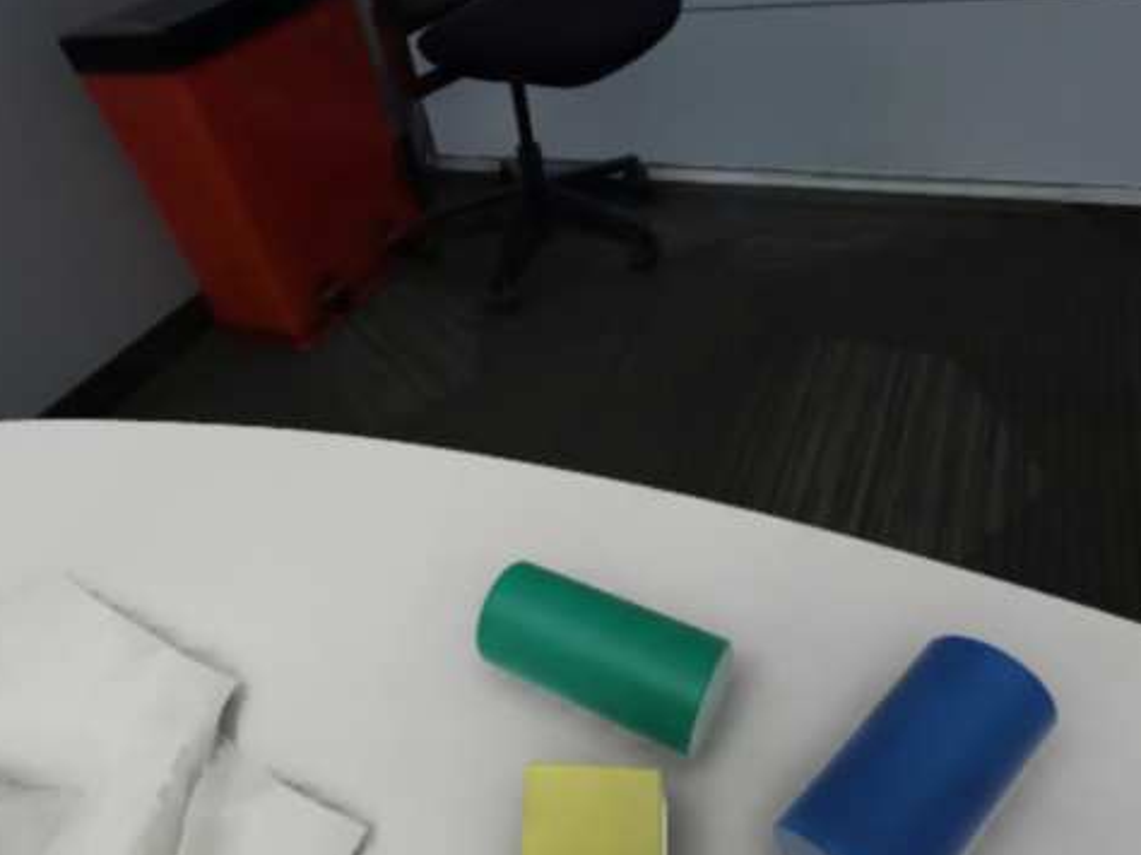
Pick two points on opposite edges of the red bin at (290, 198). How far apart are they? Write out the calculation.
Actual span ≈ 58.3 cm
Edge pixels: (154, 204), (387, 107)
Span in pixels = √((387 − 154)² + (204 − 107)²) = 252 px
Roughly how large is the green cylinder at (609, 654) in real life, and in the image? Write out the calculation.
Actual span ≈ 6.4 cm
Edge pixels: (486, 597), (719, 705)
Span in pixels = √((719 − 486)² + (705 − 597)²) = 257 px
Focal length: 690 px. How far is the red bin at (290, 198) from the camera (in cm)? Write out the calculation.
Distance from the camera = focal length × actual span / span in pixels = 690 × 58.3 / 252 = 159.6 cm
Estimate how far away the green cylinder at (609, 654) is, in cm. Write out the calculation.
Distance from the camera = focal length × actual span / span in pixels = 690 × 6.4 / 257 = 17.2 cm
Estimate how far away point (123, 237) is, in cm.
151.7
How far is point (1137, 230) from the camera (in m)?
1.472
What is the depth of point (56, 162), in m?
1.367
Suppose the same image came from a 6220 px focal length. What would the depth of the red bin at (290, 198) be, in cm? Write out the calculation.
Distance from the camera = focal length × actual span / span in pixels = 6220 × 58.3 / 252 = 1439.0 cm
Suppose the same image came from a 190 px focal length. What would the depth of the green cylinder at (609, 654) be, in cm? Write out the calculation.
Distance from the camera = focal length × actual span / span in pixels = 190 × 6.4 / 257 = 4.7 cm
